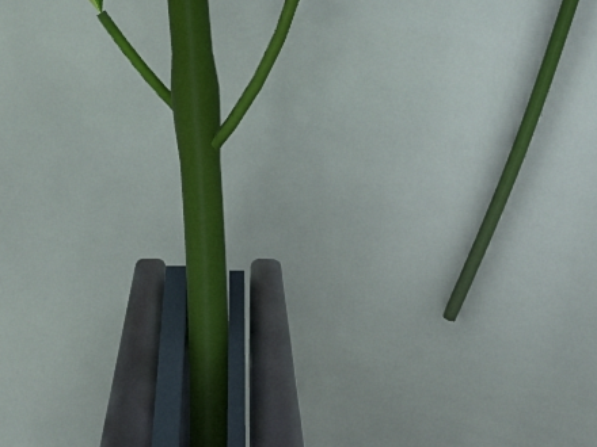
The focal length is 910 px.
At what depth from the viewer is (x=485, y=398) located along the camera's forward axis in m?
0.272

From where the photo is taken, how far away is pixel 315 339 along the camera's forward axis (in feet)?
0.912

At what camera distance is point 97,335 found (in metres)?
0.291

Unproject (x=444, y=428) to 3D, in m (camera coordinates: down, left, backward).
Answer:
(0.061, -0.043, -0.275)

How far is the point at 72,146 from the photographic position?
282 millimetres

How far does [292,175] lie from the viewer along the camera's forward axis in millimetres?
271

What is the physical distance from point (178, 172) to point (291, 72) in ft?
0.152

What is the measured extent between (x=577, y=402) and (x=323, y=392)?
0.073 meters

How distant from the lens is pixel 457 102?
25.9 centimetres

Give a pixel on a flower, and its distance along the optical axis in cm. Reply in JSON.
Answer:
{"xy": [529, 121], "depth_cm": 24.7}

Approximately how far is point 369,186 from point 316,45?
1.72 inches

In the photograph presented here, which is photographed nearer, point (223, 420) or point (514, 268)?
point (223, 420)

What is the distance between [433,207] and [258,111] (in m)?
0.058

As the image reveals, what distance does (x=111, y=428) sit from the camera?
99mm

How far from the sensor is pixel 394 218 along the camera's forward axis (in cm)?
26.7

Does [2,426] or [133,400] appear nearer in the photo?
[133,400]

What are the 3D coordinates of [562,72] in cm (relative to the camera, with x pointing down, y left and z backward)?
(-4.1, -7.2, -25.2)

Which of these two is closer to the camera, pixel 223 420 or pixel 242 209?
pixel 223 420
